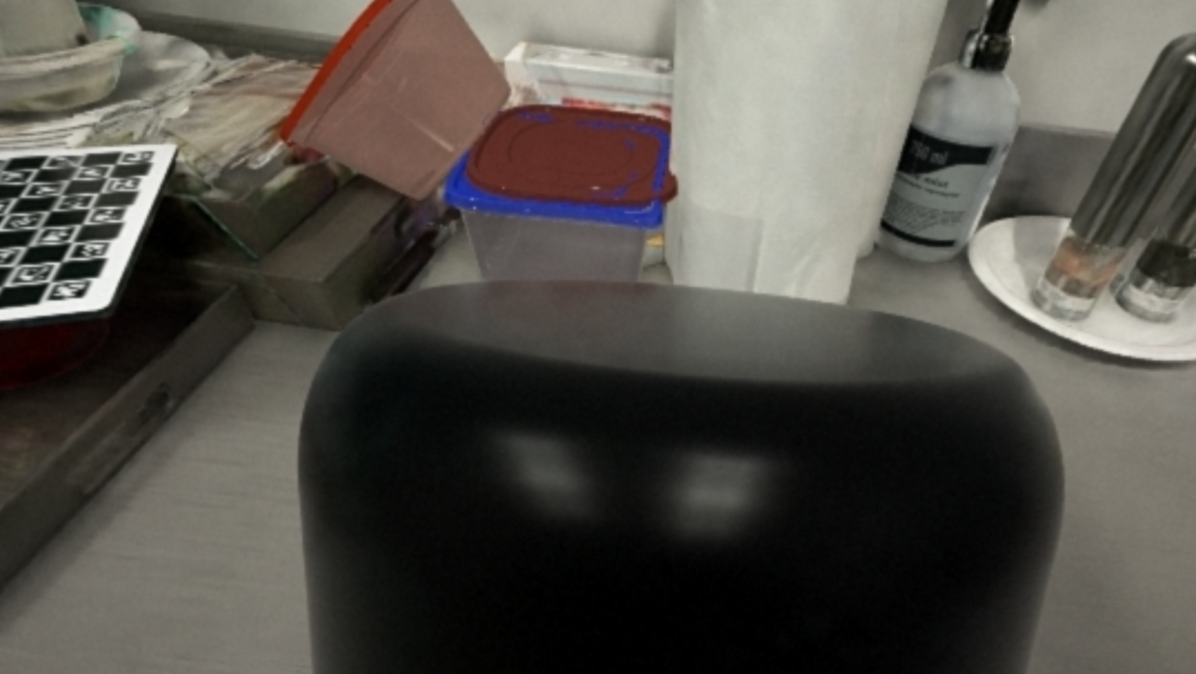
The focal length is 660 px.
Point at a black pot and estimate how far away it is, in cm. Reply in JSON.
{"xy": [685, 661], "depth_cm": 12.4}
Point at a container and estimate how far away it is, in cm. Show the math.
Location: (425, 125)
Endpoints: (351, 168), (469, 26)
Apparent span = sqrt((469 - 351)^2 + (168 - 26)^2) = 185 px
True span: about 14.1 cm
Distance = focal length * true span / apparent span = 660 * 14.1 / 185 = 50.3 cm
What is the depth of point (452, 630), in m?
0.13
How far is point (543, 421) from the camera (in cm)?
12.7
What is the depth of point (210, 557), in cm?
35.2
